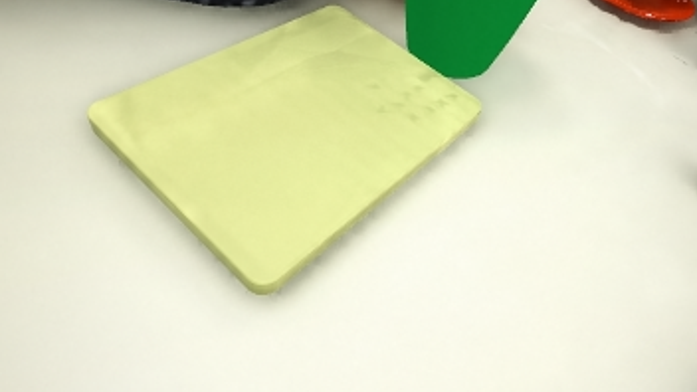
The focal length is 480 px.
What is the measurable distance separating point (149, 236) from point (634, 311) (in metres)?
0.180

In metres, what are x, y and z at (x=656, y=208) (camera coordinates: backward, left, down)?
(-0.207, -0.147, 0.005)

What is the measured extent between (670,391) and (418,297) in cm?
9.2

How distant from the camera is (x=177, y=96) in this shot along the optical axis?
8.13 inches

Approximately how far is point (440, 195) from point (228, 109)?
0.314ft

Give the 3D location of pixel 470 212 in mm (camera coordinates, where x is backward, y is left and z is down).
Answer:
(-196, -54, 5)

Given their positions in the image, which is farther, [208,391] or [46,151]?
[46,151]

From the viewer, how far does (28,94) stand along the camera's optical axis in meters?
0.212

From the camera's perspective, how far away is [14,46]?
0.748 feet

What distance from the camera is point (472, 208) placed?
7.78 inches

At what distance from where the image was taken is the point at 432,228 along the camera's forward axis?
190mm

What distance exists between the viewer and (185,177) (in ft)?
0.603

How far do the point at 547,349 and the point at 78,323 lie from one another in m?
0.148

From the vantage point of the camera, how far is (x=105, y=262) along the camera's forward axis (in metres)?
0.173

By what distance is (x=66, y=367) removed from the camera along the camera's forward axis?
0.154 meters
